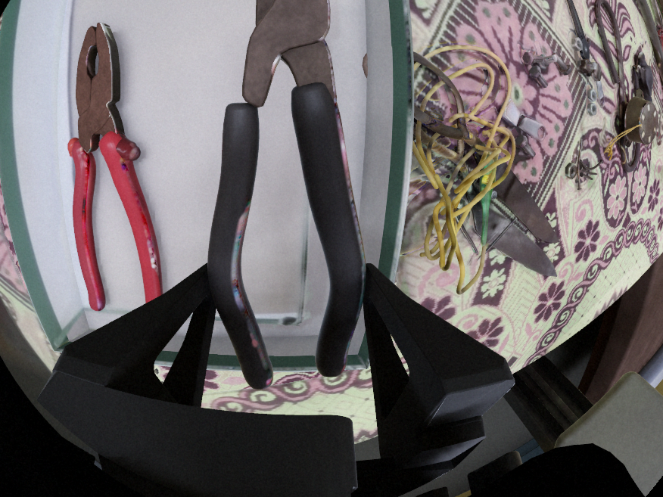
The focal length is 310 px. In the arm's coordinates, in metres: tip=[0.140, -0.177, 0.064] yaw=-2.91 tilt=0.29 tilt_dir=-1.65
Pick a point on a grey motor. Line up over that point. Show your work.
Grey motor: at (644, 125)
Spot straight below the gripper: (284, 220)
Error right in the picture ≈ 0.368 m
Error up in the picture ≈ 0.101 m
Picture right, in the arm's axes = (cos(yaw), sin(yaw)) = (cos(-2.91), sin(-2.91)) = (-0.973, -0.230)
Picture up, in the arm's axes = (-sin(yaw), cos(yaw)) = (0.230, -0.973)
Move = error right * picture right + error up * picture up = 0.368 * (-0.973, -0.230) + 0.101 * (0.230, -0.973) = (-0.335, -0.183) m
Target = tip + move = (0.140, -0.177) + (-0.335, -0.183) = (-0.195, -0.360) m
Distance to move = sqrt((-0.335)^2 + (-0.183)^2) = 0.382 m
Lined up before moving (within 0.02 m)? 0.382 >= 0.02, so no
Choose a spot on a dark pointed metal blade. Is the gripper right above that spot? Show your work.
Dark pointed metal blade: at (521, 252)
Spot straight below the gripper: (284, 220)
Error right in the picture ≈ 0.211 m
Error up in the picture ≈ -0.037 m
Picture right, in the arm's axes = (cos(yaw), sin(yaw)) = (cos(-2.91), sin(-2.91)) = (-0.973, -0.230)
Picture up, in the arm's axes = (-sin(yaw), cos(yaw)) = (0.230, -0.973)
Move = error right * picture right + error up * picture up = 0.211 * (-0.973, -0.230) + (-0.037) * (0.230, -0.973) = (-0.214, -0.013) m
Target = tip + move = (0.140, -0.177) + (-0.214, -0.013) = (-0.074, -0.190) m
Distance to move = sqrt((-0.214)^2 + (-0.013)^2) = 0.214 m
Lined up (within 0.02 m)? 0.214 >= 0.02, so no
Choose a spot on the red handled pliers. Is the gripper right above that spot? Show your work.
Red handled pliers: at (116, 148)
Spot straight below the gripper: (284, 220)
Error right in the picture ≈ -0.102 m
Error up in the picture ≈ 0.054 m
Picture right, in the arm's axes = (cos(yaw), sin(yaw)) = (cos(-2.91), sin(-2.91)) = (-0.973, -0.230)
Picture up, in the arm's axes = (-sin(yaw), cos(yaw)) = (0.230, -0.973)
Move = error right * picture right + error up * picture up = -0.102 * (-0.973, -0.230) + 0.054 * (0.230, -0.973) = (0.112, -0.029) m
Target = tip + move = (0.140, -0.177) + (0.112, -0.029) = (0.252, -0.206) m
Distance to move = sqrt(0.112^2 + (-0.029)^2) = 0.116 m
Lined up (within 0.02 m)? 0.116 >= 0.02, so no
